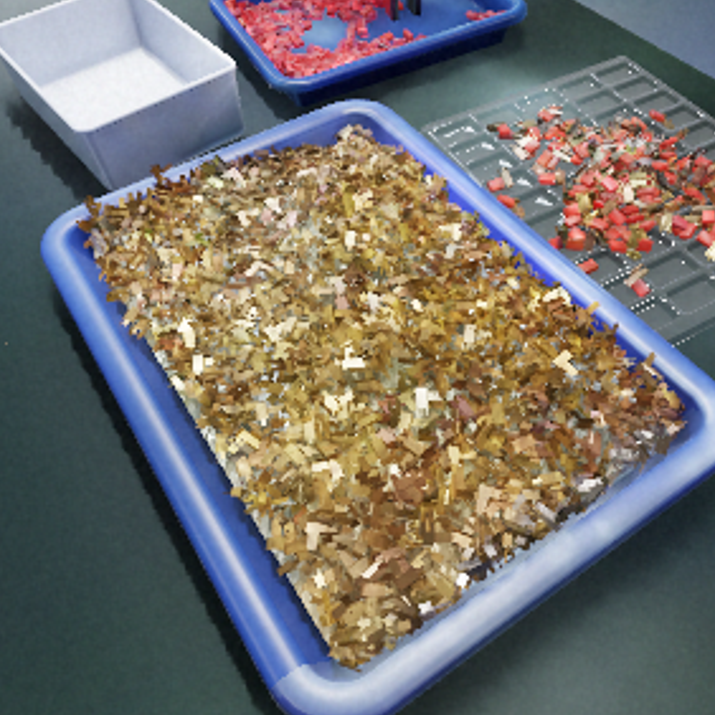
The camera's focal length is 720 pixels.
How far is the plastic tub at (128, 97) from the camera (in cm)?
56.6
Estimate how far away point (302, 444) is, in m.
0.37
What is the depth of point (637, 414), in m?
0.37
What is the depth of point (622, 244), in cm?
48.0
